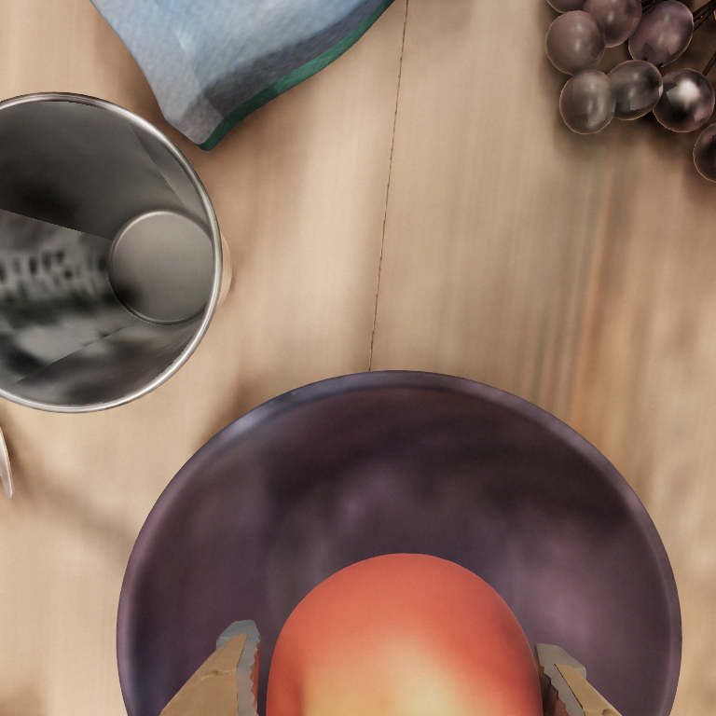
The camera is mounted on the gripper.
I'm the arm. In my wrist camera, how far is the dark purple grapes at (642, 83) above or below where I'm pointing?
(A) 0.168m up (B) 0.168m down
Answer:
A
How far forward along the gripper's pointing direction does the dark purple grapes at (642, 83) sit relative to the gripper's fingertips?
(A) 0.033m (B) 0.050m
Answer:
A
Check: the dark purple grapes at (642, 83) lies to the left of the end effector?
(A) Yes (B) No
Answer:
B
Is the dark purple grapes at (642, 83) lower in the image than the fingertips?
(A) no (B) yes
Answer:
A
